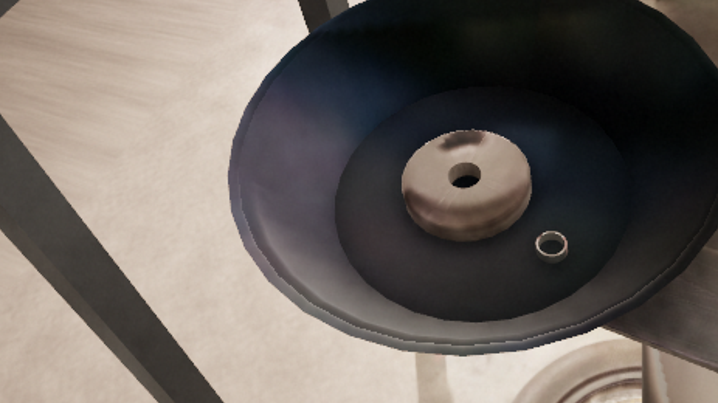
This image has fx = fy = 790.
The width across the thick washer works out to 2.1 in.
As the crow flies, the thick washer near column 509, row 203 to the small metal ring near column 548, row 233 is 0.7 in.
